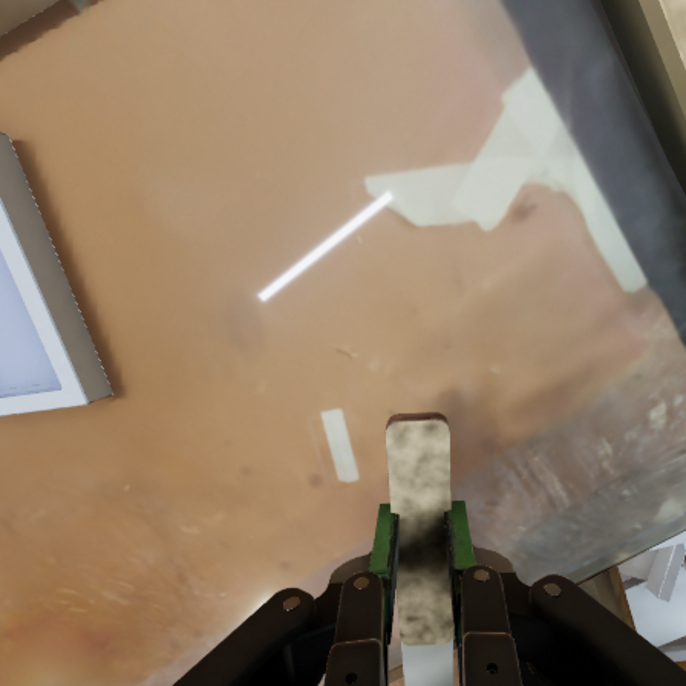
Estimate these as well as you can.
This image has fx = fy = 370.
The 3D distance between the point at [262, 646] and the point at [527, 683] comes to seventeen inches.
The 3D distance between the point at [13, 219] and the point at [81, 372] comes to three inches.
The 3D distance between the point at [81, 392] and the point at [590, 617] comes to nine inches.
From the viewpoint of this photo, the point at [13, 219] is eight inches away.
